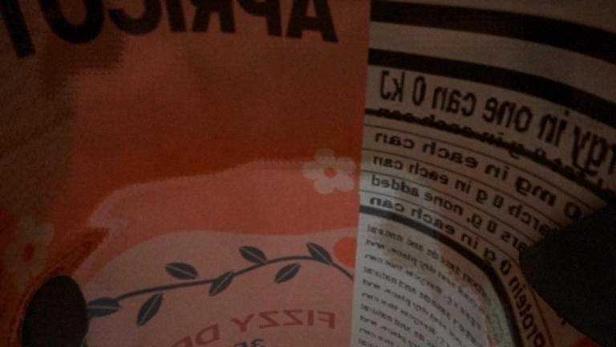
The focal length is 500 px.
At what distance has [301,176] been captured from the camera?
0.275ft

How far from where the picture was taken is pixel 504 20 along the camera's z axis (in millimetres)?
57

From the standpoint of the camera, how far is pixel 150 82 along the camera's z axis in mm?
67

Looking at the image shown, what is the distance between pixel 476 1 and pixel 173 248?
6.1 centimetres

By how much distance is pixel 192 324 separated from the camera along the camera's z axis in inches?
3.84

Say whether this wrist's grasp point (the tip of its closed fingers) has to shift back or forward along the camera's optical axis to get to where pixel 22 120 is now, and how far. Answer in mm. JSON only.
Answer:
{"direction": "back", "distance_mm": 23}

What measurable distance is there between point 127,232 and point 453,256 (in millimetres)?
52

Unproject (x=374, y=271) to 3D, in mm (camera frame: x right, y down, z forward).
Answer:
(12, 18, 94)

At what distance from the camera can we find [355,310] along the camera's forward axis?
10.2cm

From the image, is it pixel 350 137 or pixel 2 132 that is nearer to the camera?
pixel 2 132

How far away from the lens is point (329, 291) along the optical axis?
0.101 metres

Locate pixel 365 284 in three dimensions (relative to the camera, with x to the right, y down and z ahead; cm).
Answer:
(1.1, 2.1, 9.7)

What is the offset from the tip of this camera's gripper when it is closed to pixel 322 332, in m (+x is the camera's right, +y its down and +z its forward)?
(0.007, 0.015, 0.028)

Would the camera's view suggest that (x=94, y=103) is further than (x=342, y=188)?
No

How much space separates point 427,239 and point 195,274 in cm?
4.2

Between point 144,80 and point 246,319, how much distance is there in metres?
0.057

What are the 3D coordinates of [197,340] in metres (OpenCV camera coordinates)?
(-0.022, 0.033, 0.100)

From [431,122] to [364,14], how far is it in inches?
0.69

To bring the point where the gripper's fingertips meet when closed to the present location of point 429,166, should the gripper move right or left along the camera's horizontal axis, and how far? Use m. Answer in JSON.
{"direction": "right", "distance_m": 0.022}

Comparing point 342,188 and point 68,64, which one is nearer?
point 68,64

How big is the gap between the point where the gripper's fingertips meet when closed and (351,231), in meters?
0.019

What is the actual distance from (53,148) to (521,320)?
61mm

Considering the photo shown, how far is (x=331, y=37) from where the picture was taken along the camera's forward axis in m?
0.068

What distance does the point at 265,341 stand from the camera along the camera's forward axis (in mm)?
108

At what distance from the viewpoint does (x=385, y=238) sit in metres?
0.089
